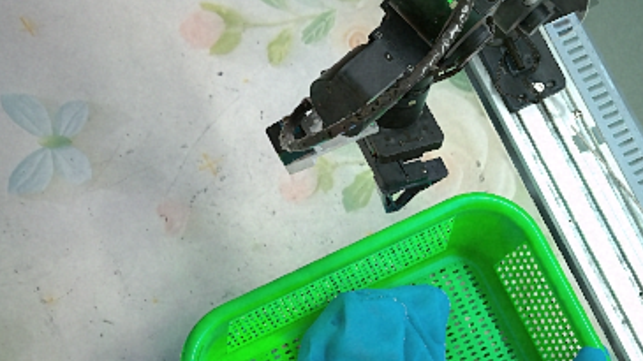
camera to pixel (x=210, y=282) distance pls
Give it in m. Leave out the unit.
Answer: 2.1
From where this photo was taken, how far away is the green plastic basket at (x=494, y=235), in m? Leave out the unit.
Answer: 2.1
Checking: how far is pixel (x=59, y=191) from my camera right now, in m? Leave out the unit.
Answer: 2.1
